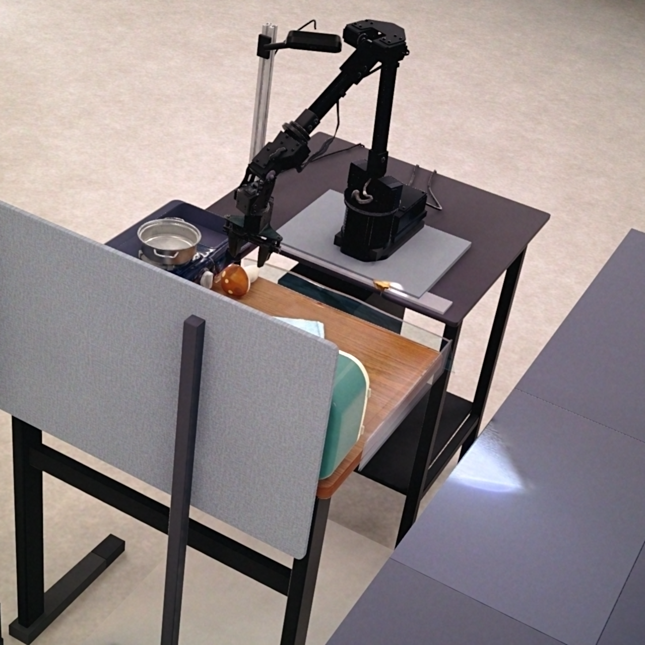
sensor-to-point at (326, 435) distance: 1.54m
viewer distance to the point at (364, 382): 1.57m
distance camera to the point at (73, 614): 2.22m
